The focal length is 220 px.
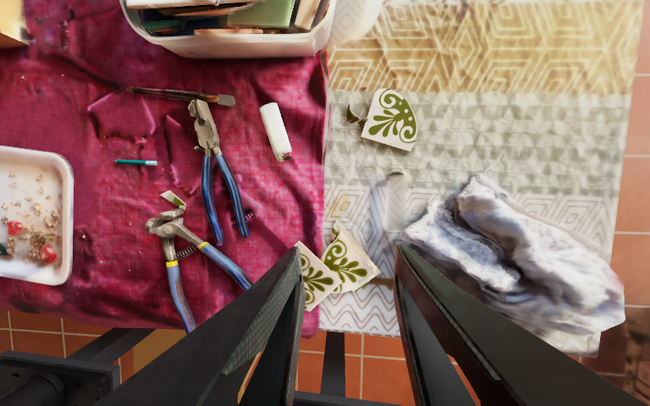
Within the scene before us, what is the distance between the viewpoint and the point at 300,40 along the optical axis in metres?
0.253

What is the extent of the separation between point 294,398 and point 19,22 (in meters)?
0.680

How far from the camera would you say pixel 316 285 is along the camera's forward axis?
1.030 ft

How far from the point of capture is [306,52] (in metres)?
0.289

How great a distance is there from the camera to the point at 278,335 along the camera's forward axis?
8.1 centimetres

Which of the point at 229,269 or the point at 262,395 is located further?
the point at 229,269

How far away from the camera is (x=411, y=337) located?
7.9cm

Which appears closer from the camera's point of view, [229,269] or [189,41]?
[189,41]

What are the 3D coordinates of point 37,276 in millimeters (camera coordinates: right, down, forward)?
(-434, 111, 338)

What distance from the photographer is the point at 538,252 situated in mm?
258

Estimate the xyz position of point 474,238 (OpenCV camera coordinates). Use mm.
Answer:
(183, 44, 274)

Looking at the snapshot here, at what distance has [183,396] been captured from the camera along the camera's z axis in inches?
1.39

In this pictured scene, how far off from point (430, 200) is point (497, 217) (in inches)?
2.89

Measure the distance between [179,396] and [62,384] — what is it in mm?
573

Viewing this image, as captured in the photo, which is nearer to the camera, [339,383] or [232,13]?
[232,13]

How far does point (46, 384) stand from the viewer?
34.7 centimetres

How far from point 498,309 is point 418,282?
0.286m
